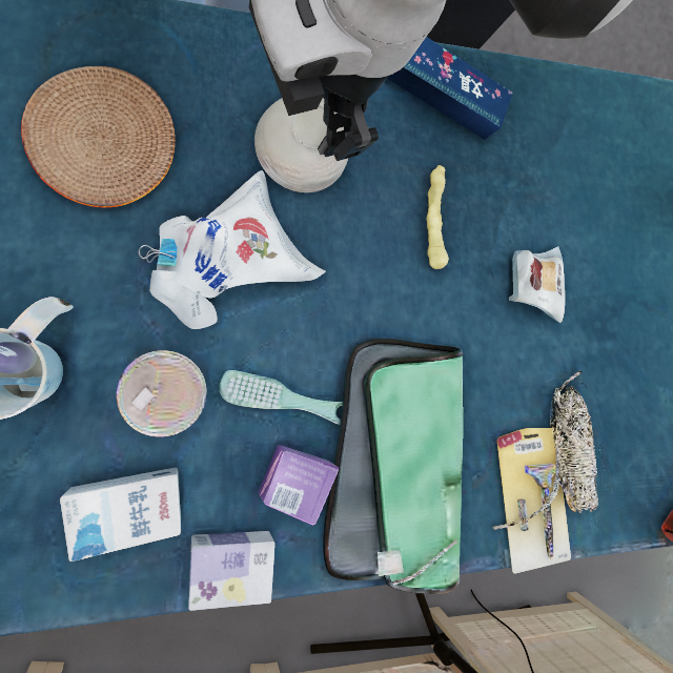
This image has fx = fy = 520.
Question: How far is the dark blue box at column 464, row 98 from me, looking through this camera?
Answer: roughly 659 millimeters

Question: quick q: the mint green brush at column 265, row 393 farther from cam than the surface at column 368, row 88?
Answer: yep

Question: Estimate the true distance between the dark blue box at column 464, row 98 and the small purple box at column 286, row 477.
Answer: roughly 513 millimeters

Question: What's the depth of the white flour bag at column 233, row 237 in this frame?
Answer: roughly 550 millimeters

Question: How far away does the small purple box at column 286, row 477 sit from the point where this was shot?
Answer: roughly 563 millimeters

